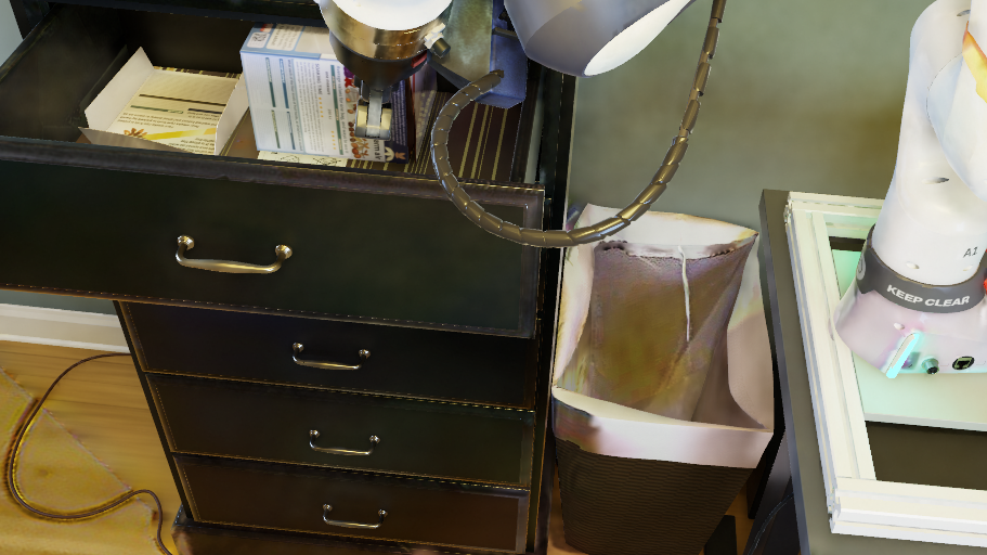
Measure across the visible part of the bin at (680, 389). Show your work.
Real span ≈ 34.9 cm
Endpoints: (551, 389), (773, 389)
Span in the image = 773 − 551 = 222 px
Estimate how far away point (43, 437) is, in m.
2.067
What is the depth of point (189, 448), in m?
1.651
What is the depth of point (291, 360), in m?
1.477
